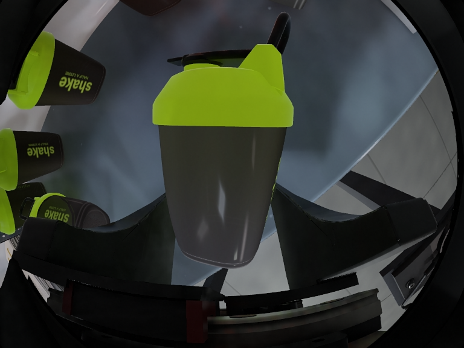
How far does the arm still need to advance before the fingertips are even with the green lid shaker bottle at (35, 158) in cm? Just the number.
5.4
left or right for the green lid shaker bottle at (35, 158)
left
